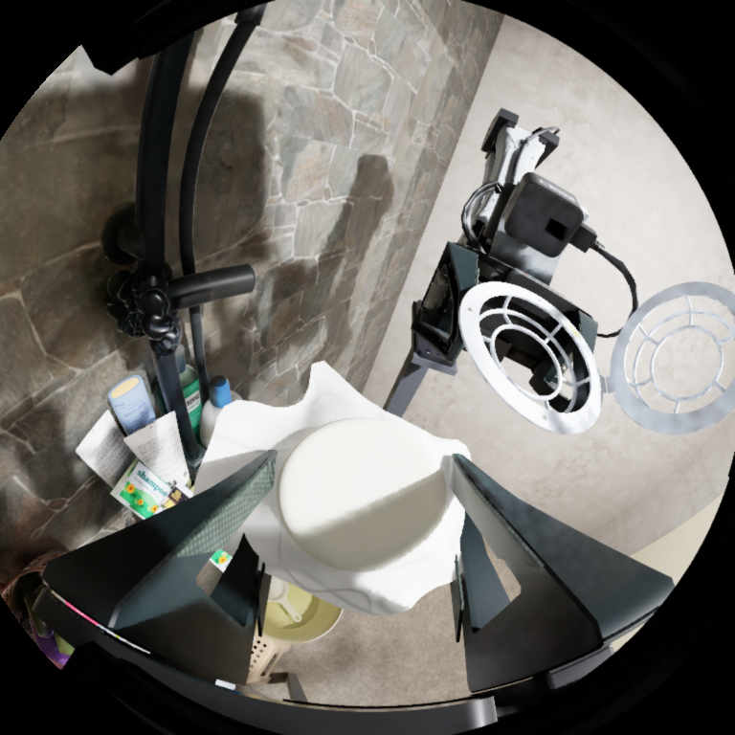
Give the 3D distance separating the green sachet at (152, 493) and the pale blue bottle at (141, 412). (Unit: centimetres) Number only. 12
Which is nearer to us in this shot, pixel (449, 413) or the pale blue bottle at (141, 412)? pale blue bottle at (141, 412)
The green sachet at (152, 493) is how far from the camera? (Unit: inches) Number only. 12
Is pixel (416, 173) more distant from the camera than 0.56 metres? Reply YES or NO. YES.
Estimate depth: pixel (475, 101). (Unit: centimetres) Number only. 79
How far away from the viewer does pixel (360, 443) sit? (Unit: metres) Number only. 0.09
